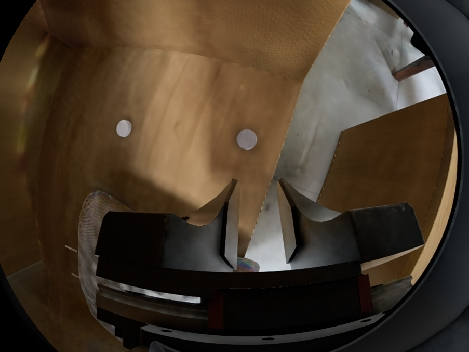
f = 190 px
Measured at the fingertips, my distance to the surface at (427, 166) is 235 millimetres.
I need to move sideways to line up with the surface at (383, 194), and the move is 213 millimetres right.
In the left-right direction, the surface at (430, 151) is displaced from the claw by 240 millimetres right.
